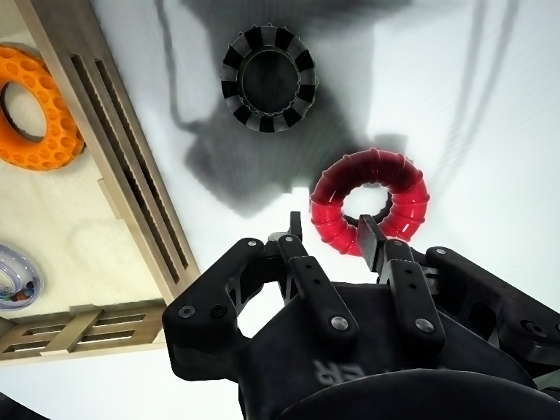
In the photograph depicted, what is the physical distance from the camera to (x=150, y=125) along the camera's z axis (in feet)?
0.668

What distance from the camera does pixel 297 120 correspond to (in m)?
0.166

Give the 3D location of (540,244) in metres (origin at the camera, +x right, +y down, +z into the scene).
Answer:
(0.242, 0.032, 0.231)

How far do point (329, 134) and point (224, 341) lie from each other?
0.552 feet

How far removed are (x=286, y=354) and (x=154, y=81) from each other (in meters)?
0.208

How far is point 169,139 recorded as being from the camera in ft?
0.681

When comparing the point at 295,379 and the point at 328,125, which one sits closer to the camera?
the point at 295,379

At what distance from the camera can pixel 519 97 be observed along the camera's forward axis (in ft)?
0.604

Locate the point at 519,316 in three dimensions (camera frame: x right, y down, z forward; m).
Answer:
(0.080, 0.036, 0.084)

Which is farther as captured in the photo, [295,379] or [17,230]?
[17,230]

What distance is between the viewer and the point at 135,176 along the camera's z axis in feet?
0.608

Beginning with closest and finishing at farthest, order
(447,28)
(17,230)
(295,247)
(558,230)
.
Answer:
(295,247)
(447,28)
(558,230)
(17,230)

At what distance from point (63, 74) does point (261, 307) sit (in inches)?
9.88

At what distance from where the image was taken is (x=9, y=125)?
0.655ft

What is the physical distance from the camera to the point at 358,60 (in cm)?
17.9

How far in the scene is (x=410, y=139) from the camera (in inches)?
7.85

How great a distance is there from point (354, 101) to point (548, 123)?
0.490 ft
